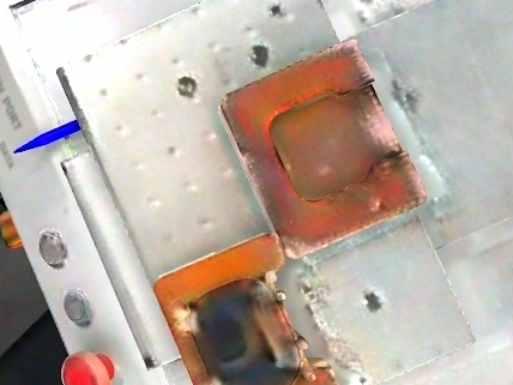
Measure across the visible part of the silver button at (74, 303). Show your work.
True size ~ 2.2 cm
Opposite edges: (68, 290), (84, 322)
Size in the image = sqrt((84 - 68)**2 + (322 - 290)**2) = 36 px
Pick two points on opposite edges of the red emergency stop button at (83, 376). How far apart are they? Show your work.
True size ~ 3.2 cm
Opposite edges: (61, 371), (110, 383)
Size in the image = sqrt((110 - 61)**2 + (383 - 371)**2) = 50 px
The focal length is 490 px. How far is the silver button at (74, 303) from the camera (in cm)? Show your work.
Distance from the camera = focal length * true size / size in the image = 490 * 2.2 / 36 = 29.9 cm
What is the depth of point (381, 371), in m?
0.238
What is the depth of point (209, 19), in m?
0.243
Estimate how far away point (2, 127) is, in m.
0.310
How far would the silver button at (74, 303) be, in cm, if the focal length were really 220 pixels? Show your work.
Distance from the camera = focal length * true size / size in the image = 220 * 2.2 / 36 = 13.4 cm
